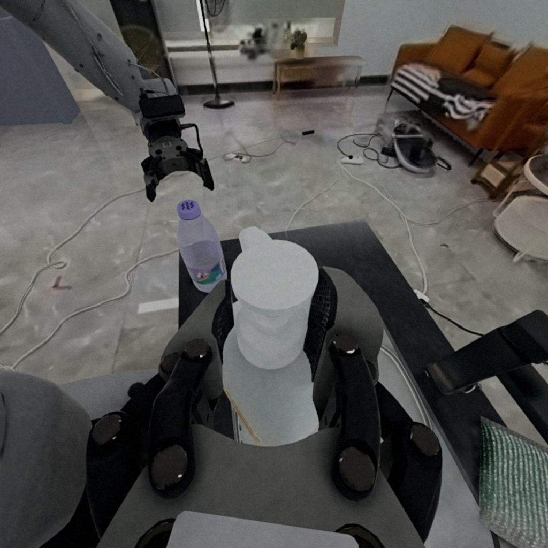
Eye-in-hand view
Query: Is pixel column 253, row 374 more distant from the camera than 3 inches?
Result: yep
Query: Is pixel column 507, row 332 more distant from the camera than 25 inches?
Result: nope
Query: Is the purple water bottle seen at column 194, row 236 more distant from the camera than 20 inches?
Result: nope
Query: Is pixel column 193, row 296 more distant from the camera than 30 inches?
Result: nope
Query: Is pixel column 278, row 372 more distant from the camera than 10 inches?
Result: nope
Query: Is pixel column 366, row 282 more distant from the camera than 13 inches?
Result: yep
